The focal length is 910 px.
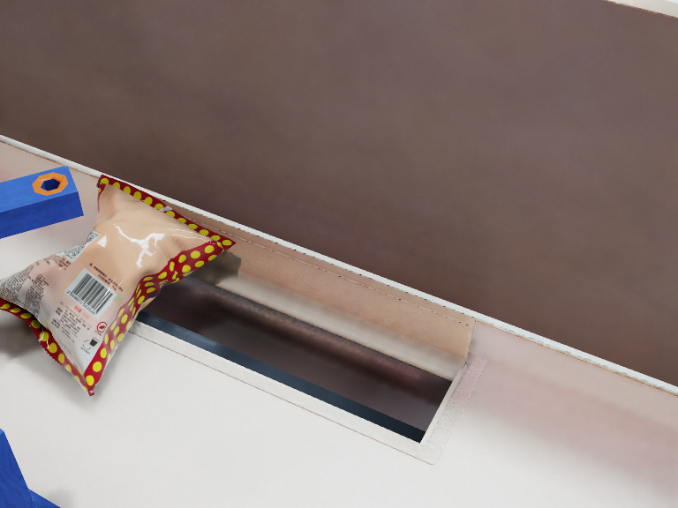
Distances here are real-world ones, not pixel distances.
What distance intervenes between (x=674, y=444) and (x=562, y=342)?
12.0 centimetres

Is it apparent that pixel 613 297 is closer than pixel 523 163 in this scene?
No

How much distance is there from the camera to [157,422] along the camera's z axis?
745mm

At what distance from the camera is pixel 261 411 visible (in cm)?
75.4

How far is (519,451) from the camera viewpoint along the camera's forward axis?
2.399 feet

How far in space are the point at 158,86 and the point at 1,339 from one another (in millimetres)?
262

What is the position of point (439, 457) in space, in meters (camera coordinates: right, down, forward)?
(0.080, 0.162, 0.726)

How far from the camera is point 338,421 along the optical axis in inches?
29.39

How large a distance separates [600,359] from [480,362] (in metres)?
0.11

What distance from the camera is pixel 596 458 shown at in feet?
2.39

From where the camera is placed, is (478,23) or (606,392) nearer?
(478,23)

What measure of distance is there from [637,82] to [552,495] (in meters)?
0.32

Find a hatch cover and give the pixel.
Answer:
[267,267]

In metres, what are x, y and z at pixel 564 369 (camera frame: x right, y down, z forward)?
(0.195, 0.100, 0.791)

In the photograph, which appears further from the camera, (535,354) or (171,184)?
(171,184)

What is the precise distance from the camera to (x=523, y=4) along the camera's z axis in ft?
1.94

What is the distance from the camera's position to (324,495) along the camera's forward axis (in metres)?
0.70

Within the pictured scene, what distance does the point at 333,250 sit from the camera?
843 mm
